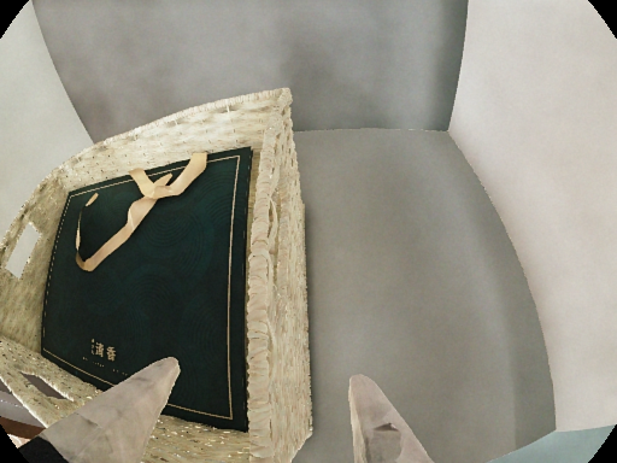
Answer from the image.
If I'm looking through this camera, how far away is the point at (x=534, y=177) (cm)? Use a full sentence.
The point at (x=534, y=177) has a depth from the camera of 18.2 cm.
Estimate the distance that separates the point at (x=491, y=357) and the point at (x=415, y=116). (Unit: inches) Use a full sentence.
A string stretched from the point at (x=491, y=357) to the point at (x=415, y=116) would measure 14.7 in.
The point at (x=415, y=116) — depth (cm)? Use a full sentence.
From the lens, the point at (x=415, y=116) is about 36.9 cm away.
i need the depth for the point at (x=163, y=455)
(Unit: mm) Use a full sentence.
From the viewpoint of this photo, the point at (x=163, y=455) is 64 mm away.
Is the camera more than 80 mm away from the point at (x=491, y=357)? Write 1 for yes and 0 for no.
1
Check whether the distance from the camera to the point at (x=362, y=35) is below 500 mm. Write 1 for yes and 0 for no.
1
